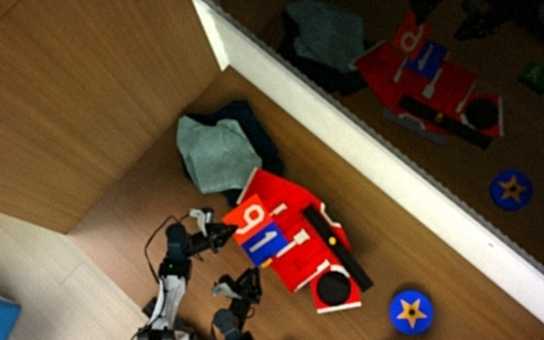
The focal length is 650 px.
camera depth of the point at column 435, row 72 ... 1.14m
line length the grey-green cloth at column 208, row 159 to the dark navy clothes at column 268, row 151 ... 0.20m
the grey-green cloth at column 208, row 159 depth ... 2.12m
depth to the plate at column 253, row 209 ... 1.91m
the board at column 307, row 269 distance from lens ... 1.97m
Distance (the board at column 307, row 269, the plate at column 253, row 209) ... 0.25m
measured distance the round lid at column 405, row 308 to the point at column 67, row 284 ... 1.61m
